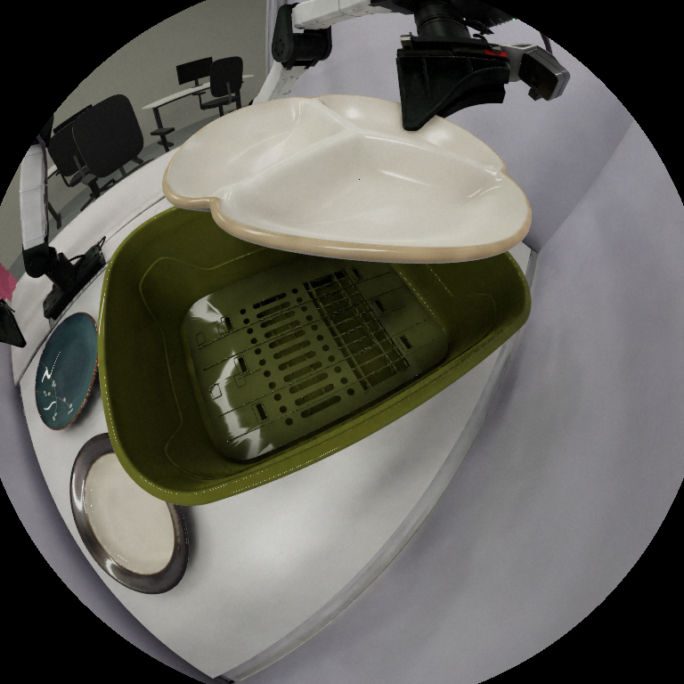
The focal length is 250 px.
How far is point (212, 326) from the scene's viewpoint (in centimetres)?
31.1

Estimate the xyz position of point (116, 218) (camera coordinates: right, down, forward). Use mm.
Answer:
(-600, -328, 426)

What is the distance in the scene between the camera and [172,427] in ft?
0.620

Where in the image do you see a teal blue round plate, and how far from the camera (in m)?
(77, 345), 0.281 m

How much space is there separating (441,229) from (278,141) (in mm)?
139

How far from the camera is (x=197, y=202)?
7.6 centimetres

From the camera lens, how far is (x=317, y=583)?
204 millimetres

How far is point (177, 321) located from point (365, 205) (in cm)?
29.9

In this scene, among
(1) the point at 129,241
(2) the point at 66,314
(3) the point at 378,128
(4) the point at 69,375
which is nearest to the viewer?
(3) the point at 378,128

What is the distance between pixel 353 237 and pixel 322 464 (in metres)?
0.256

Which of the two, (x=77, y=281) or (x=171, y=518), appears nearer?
(x=171, y=518)

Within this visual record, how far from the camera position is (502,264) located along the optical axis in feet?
0.731

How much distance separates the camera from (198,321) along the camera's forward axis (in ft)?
1.020

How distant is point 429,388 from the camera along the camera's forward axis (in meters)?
0.148

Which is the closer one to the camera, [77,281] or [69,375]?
[69,375]

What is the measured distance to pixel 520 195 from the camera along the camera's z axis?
0.334ft

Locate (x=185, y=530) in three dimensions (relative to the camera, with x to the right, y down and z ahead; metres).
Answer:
(-0.176, 0.212, 0.190)

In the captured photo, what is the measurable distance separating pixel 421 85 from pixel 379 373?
329 mm
